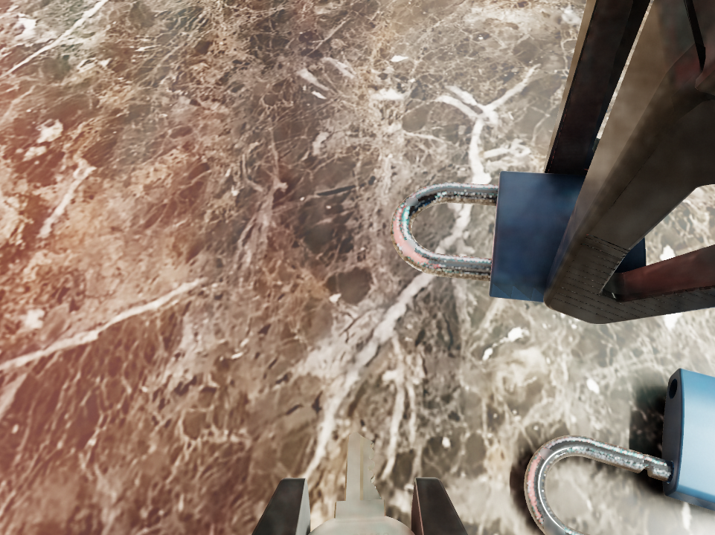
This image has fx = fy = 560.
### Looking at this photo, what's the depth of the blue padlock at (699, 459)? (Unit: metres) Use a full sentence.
From the viewpoint of this photo, the blue padlock at (699, 459) is 0.153 metres away.

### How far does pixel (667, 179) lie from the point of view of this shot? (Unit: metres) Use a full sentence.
In camera coordinates, pixel (667, 179) has a depth of 0.078 metres.

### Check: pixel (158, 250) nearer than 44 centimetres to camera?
yes

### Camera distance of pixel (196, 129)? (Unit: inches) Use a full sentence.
Along the camera's viewing axis, pixel (196, 129) is 10.4 inches out.

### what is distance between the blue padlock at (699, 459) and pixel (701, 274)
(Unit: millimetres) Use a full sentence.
In the real scene, the blue padlock at (699, 459) and pixel (701, 274) are separated by 73 millimetres, point to point.

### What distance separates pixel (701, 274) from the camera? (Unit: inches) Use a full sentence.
From the viewpoint of this photo, pixel (701, 274) is 4.3 inches away.

